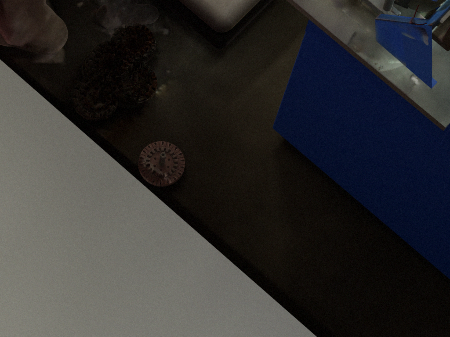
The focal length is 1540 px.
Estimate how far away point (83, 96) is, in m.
4.32
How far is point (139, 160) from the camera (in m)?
4.28
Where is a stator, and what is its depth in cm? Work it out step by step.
Pixel: (91, 99)
Edges: (73, 90), (115, 110)
Apparent size = sqrt((115 - 73)^2 + (110 - 90)^2) = 47 px
Physical size: about 13.0 cm
Depth = focal length * physical size / apparent size = 1540 * 13.0 / 47 = 426.0 cm
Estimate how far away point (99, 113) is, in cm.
431.1
